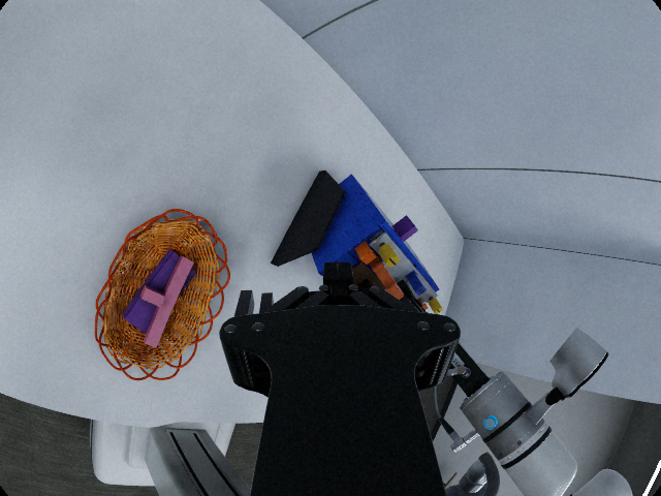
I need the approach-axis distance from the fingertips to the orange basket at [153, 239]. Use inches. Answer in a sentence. In the pointing direction, the distance still to close between the jaws and the orange basket at [153, 239] is 3.4 inches.
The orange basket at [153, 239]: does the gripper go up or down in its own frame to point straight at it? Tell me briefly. Move down.
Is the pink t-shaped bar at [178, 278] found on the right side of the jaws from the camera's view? no
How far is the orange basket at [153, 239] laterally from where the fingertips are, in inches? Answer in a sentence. The lateral offset of the orange basket at [153, 239] from the gripper fingertips is 7.2 inches left.
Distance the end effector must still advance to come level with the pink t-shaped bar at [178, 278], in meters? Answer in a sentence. The axial distance from the jaws to the pink t-shaped bar at [178, 278] is 0.076 meters.
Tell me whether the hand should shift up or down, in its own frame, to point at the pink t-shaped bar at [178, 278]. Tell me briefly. Move down.
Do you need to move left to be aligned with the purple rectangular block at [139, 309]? yes
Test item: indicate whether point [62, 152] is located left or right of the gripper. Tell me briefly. Relative to the gripper, point [62, 152] is on the left.
